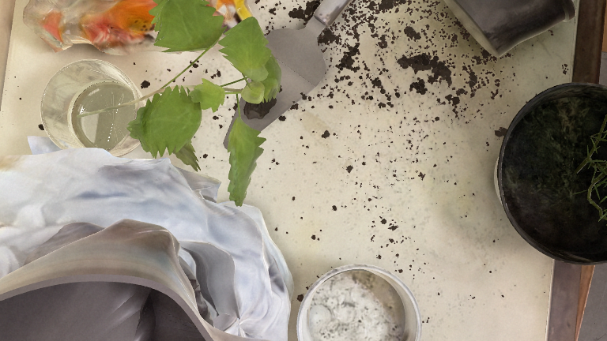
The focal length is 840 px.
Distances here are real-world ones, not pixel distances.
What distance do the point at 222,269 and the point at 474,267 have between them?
235 mm

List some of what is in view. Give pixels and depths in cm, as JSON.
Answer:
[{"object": "green herb cutting", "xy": [182, 114], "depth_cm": 55.2}]

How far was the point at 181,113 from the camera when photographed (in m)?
0.55

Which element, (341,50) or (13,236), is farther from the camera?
(341,50)

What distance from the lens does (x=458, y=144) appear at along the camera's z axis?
0.75m

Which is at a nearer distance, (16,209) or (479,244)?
(16,209)

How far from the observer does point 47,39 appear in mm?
688

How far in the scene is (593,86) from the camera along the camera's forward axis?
0.64m

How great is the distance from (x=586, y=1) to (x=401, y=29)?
16.8cm

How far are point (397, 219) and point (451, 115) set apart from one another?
10.4cm

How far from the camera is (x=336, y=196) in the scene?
2.437 ft

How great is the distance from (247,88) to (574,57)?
0.34 meters

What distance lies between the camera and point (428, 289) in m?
0.74

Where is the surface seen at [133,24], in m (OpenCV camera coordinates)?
(-0.151, -0.130, 0.749)

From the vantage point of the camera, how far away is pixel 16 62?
75.0 cm

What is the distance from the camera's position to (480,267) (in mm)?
739

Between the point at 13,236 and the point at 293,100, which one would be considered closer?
the point at 13,236

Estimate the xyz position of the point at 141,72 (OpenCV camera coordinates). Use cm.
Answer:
(-14.4, -8.8, 75.0)
